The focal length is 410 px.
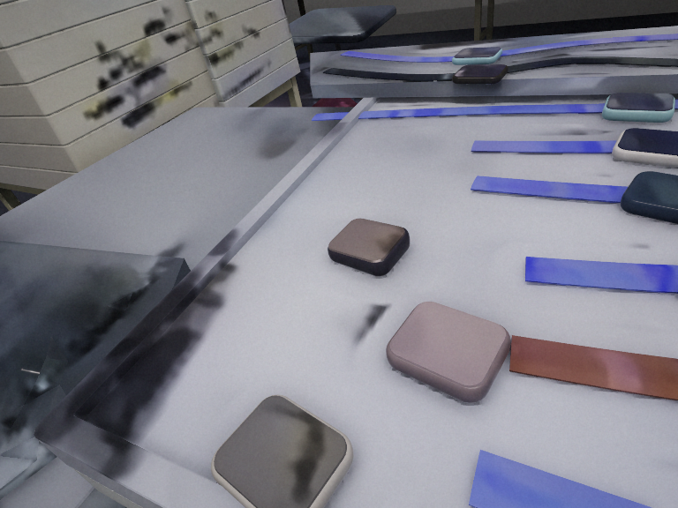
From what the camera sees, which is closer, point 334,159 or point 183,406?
point 183,406

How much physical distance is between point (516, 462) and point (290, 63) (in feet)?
3.659

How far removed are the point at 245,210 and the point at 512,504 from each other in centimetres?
36.5

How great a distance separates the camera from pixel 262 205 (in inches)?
12.47

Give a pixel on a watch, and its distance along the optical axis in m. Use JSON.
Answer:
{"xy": [631, 104], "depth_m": 0.333}

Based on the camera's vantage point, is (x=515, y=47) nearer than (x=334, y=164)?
No

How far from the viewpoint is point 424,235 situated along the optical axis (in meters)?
0.263

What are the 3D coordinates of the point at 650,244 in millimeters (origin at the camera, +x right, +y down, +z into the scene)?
(169, -5, 221)

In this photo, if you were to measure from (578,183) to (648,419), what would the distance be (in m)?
0.175

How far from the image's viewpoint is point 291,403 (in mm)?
172

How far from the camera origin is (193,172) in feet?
1.784

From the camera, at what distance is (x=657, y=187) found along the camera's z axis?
0.243 metres

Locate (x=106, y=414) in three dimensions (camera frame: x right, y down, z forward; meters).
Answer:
(-0.112, 0.077, 0.196)

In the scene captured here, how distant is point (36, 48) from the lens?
0.589m

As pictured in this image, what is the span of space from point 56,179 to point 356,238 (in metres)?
0.701

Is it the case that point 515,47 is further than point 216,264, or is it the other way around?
point 515,47

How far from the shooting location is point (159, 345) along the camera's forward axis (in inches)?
8.89

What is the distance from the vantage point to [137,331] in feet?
0.752
